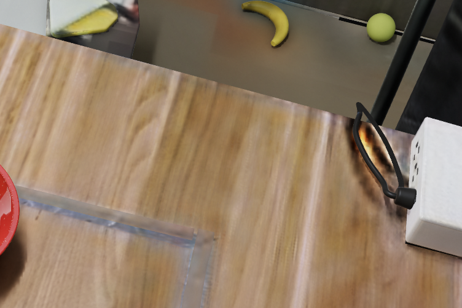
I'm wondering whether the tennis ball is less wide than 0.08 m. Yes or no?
Yes.
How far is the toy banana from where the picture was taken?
It's roughly 2.6 m from the lens.
